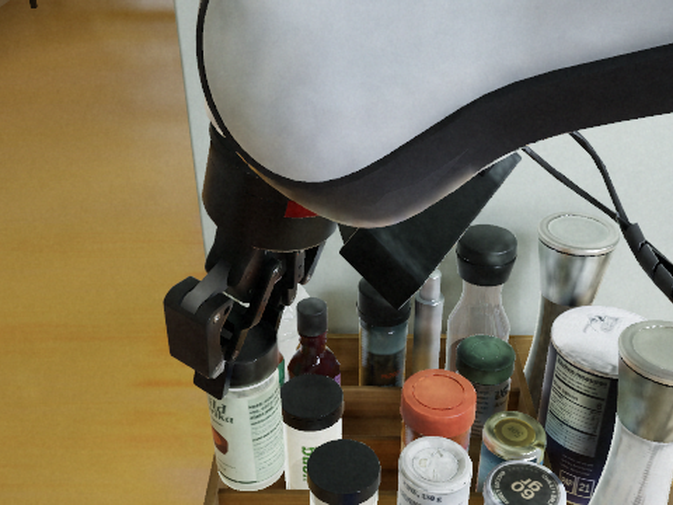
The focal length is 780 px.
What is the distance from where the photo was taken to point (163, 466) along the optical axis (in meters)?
1.907

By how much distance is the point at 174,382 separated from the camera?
217.3 centimetres

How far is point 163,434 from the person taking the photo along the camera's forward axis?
2.001 m

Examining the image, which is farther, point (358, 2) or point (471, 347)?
point (471, 347)

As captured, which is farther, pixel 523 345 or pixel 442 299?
pixel 523 345

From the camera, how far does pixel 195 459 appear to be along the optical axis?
75.83 inches

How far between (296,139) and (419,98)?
1.39 inches

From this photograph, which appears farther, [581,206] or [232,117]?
[581,206]

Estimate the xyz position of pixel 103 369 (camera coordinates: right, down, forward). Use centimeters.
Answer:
(-67.3, 33.8, 222.2)

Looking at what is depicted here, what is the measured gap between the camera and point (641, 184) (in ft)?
2.244

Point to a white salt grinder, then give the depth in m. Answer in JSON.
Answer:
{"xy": [631, 476], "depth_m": 0.543}

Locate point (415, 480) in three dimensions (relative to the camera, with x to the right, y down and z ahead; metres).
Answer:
(0.052, 0.151, 0.516)

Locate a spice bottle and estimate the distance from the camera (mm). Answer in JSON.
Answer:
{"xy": [251, 450], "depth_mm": 492}

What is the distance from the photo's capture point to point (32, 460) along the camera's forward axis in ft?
6.315

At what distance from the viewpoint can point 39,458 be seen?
193.3 centimetres

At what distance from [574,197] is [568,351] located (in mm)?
166

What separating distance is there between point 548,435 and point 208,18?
0.511 meters

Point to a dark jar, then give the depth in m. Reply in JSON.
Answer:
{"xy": [391, 349], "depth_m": 0.686}

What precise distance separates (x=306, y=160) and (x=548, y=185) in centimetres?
52.2

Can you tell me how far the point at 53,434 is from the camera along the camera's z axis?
2.003 meters
